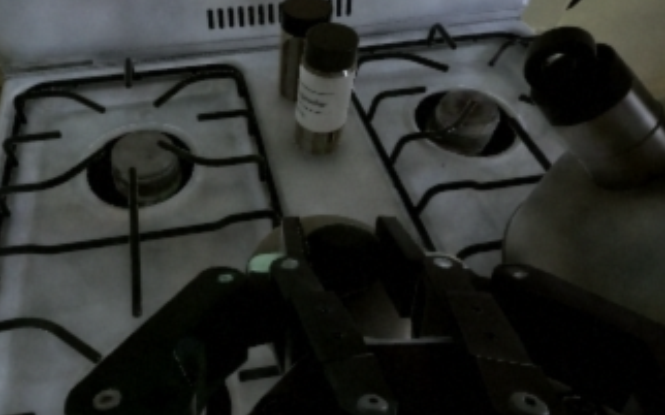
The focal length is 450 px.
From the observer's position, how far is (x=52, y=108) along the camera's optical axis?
0.425 meters

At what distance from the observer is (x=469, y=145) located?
19.25 inches

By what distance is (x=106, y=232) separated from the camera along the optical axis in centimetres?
35.0

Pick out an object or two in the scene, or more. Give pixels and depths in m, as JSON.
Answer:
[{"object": "powder spice bottle", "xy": [325, 116], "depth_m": 0.367}]

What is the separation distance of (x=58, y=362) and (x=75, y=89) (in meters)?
0.291

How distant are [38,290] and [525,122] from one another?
0.490m

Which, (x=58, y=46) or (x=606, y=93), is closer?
(x=606, y=93)

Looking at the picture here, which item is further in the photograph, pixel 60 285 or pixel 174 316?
pixel 60 285

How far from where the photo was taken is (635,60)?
1.159 metres

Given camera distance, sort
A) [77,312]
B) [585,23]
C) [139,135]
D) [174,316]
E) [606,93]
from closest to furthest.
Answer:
[174,316], [606,93], [77,312], [139,135], [585,23]

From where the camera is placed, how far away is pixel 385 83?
526 millimetres

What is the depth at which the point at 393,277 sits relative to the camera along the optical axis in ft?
0.513

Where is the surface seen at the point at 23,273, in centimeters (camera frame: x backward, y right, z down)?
(-31.4, -24.9, 5.3)

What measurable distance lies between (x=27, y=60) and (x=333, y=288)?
1.452 ft

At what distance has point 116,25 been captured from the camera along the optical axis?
1.409ft

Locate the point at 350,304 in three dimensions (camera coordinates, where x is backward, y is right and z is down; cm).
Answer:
(-17.4, 0.4, 3.8)

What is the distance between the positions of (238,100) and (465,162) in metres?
0.233

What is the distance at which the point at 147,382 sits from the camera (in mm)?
78
